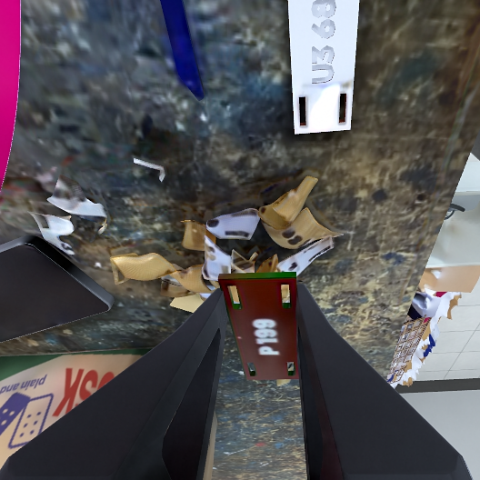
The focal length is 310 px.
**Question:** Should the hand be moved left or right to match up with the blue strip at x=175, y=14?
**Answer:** left

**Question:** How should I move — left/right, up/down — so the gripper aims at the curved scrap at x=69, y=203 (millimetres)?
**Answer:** left: 112 and up: 8

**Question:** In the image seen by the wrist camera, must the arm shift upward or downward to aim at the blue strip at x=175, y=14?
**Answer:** up

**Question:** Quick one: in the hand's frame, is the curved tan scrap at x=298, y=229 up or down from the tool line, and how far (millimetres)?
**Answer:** down: 11

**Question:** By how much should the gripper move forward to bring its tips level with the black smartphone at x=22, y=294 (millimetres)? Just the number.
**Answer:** 75

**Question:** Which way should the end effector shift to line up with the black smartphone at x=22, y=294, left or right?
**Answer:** left

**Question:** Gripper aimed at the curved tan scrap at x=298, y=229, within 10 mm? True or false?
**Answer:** False

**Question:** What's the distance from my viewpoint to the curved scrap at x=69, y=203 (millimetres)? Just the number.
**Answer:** 174

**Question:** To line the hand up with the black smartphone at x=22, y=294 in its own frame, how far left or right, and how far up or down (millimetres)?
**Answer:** left: 180 and down: 72

